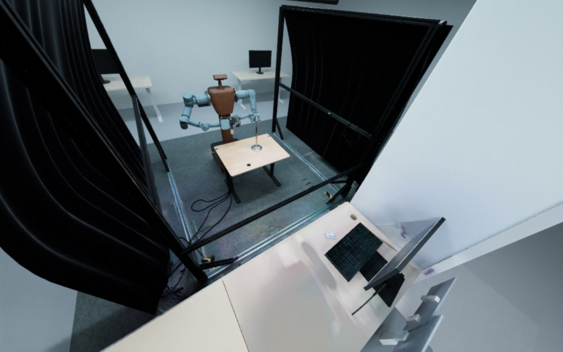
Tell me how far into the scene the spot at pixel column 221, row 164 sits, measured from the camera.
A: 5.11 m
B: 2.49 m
B

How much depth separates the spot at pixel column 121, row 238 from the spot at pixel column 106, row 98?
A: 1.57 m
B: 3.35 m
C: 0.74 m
C

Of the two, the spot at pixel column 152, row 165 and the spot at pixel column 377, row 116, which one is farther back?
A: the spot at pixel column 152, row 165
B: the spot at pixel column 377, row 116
A

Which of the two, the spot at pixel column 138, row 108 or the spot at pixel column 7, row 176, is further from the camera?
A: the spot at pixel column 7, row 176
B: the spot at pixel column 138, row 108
B

